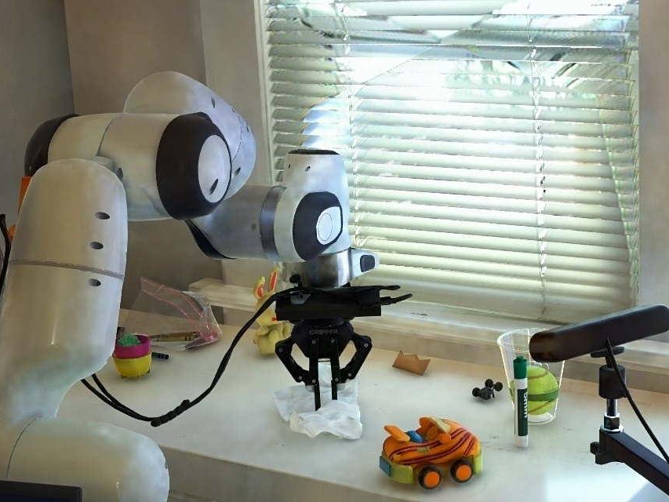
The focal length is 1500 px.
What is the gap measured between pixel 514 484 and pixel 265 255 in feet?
1.37

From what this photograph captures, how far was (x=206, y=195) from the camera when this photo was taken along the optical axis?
58.31 inches

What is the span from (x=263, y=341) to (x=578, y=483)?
660mm

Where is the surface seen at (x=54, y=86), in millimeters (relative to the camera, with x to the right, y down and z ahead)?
(-469, -276, 2516)

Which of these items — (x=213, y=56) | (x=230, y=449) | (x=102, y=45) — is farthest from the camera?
(x=102, y=45)

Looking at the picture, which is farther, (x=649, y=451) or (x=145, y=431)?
(x=145, y=431)

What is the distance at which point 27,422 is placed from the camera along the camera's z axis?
140.0 centimetres

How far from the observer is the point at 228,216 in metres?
1.88

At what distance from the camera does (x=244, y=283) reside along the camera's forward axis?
2425mm

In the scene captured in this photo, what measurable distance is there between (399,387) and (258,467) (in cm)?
32.5

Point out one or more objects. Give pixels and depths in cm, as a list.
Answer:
- orange toy car [459, 452]: 181.0 cm
- marker [522, 409]: 189.3 cm
- clear plastic bag [167, 316]: 234.7 cm

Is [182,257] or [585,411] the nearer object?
[585,411]

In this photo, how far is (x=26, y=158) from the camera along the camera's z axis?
1.52m

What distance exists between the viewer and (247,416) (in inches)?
81.55

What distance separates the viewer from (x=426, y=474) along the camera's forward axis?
70.42 inches

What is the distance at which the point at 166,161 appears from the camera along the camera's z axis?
4.787 ft

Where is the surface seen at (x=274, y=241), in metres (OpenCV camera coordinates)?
(-0.074, -0.012, 1.854)

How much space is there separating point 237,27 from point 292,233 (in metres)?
0.57
